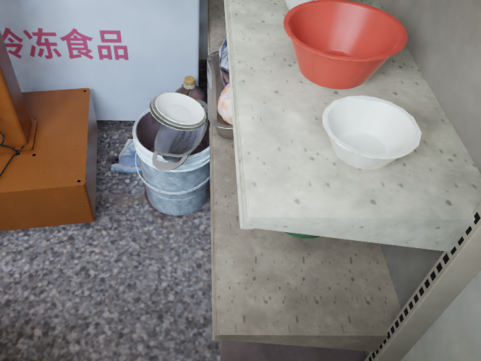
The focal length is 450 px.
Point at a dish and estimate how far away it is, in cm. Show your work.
Location: (179, 109)
Endpoints: (155, 100), (203, 116)
Apparent span = √((203 − 155)² + (116 − 100)²) = 51 px
True span ≈ 17.5 cm
Depth = focal length × true span ÷ apparent span = 450 × 17.5 ÷ 51 = 154.4 cm
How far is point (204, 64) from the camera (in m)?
2.48
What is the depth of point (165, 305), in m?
1.49
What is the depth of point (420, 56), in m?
0.96
